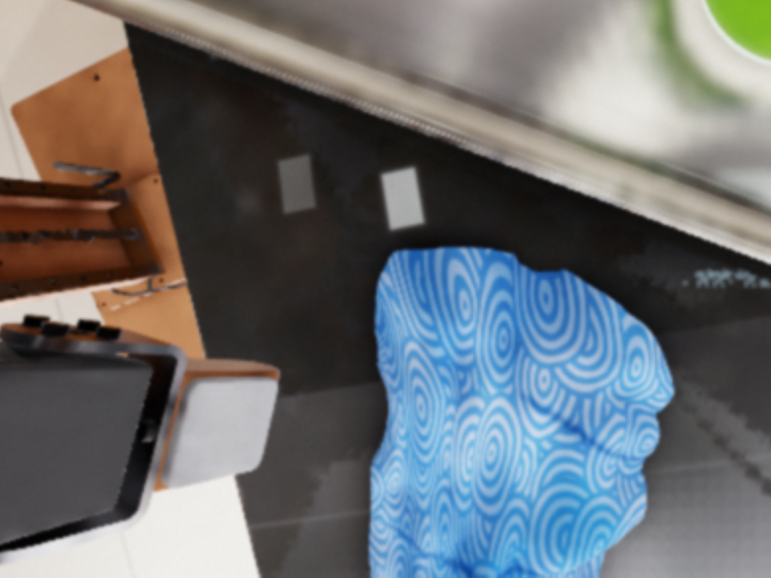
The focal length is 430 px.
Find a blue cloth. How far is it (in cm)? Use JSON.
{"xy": [503, 361], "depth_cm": 16.5}
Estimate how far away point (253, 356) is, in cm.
19.5
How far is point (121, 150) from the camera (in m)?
0.696
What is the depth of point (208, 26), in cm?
15.8
